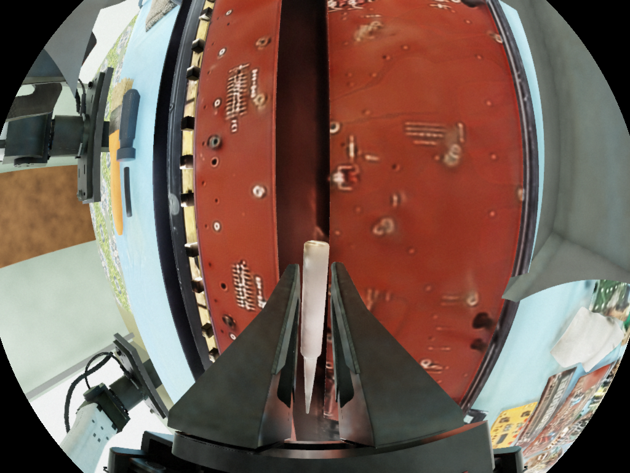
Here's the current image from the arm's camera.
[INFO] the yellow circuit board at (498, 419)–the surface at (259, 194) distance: 24.5 centimetres
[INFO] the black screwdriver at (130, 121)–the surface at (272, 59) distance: 16.6 centimetres
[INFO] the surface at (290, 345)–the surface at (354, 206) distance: 6.9 centimetres
